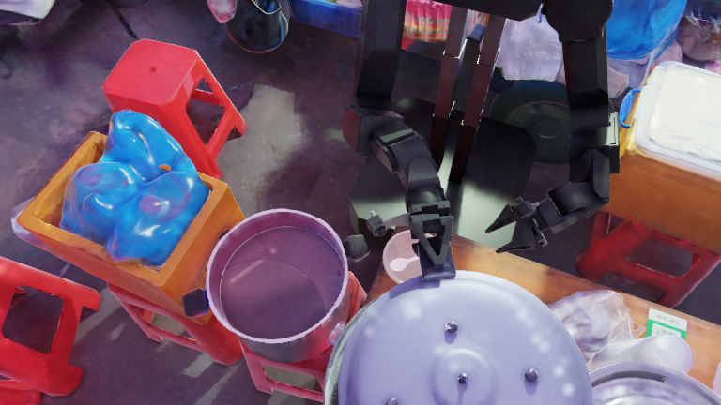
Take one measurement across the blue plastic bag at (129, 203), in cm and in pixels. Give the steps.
True size ≈ 31.4 cm
Opposite edges: (102, 245), (173, 137)
Size in the image = √((173 − 102)² + (245 − 137)²) = 129 px
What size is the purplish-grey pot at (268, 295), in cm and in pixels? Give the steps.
True size ≈ 38.0 cm
Opposite edges: (216, 245), (348, 316)
Size in the image = √((348 − 216)² + (316 − 245)²) = 150 px
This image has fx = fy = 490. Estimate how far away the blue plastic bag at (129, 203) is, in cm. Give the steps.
Distance from the camera = focal length × true size / size in the image = 490 × 31.4 / 129 = 119.3 cm
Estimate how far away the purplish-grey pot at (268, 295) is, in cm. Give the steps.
Distance from the camera = focal length × true size / size in the image = 490 × 38.0 / 150 = 124.1 cm
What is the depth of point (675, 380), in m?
0.78
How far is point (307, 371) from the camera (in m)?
1.37
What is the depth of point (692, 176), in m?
1.27
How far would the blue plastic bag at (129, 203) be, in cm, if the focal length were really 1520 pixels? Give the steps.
Distance from the camera = focal length × true size / size in the image = 1520 × 31.4 / 129 = 370.0 cm
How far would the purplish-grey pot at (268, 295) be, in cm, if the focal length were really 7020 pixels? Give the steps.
Distance from the camera = focal length × true size / size in the image = 7020 × 38.0 / 150 = 1778.4 cm
